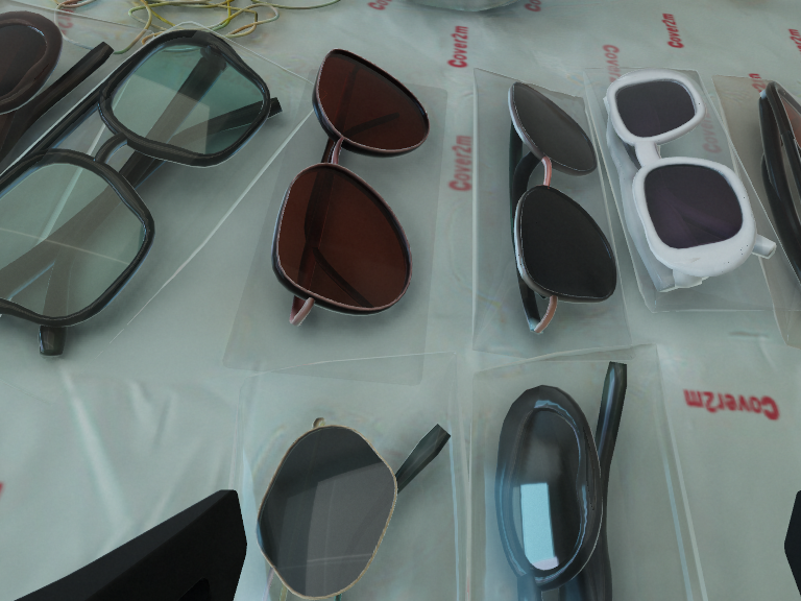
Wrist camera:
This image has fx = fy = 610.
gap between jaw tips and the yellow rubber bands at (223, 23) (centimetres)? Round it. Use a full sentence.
The yellow rubber bands at (223, 23) lie roughly 32 cm from the fingertips.
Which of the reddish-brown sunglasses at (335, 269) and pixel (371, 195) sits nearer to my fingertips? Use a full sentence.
Of the reddish-brown sunglasses at (335, 269) and pixel (371, 195), the fingers are closer to the reddish-brown sunglasses at (335, 269).
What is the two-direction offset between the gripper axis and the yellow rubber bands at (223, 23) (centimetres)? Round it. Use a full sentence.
The in-plane displacement from the gripper axis to the yellow rubber bands at (223, 23) amounts to 14 cm to the left and 9 cm up.
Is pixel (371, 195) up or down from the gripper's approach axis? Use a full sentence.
For pointing at pixel (371, 195), the required vertical shift in gripper coordinates is up.
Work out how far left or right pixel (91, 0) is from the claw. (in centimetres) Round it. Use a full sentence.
With respect to the gripper tips, the lateral displacement of pixel (91, 0) is 21 cm to the left.
